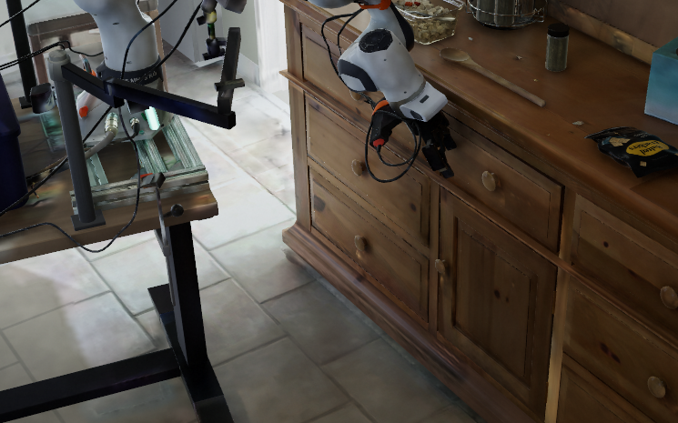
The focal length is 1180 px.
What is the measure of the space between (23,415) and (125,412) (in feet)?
0.840

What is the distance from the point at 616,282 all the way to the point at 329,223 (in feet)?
3.591

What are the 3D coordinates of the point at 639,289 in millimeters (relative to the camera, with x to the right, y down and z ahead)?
(553, 144, 2169)

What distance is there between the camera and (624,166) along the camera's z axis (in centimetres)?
210.8

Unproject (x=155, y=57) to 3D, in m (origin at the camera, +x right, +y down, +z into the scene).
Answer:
(-0.376, -0.315, 2.408)

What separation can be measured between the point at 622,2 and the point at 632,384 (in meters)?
0.792

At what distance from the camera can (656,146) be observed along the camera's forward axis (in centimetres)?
210.4

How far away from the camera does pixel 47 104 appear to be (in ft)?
8.640

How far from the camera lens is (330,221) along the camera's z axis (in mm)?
3152

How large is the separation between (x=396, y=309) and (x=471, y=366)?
298 millimetres

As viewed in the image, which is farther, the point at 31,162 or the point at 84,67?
the point at 84,67

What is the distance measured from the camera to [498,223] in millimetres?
2465

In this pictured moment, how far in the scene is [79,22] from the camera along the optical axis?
383.7cm

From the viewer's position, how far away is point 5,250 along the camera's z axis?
7.219 feet

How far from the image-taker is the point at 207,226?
3557mm

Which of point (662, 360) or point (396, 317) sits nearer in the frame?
point (662, 360)

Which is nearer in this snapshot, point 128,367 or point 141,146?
point 141,146
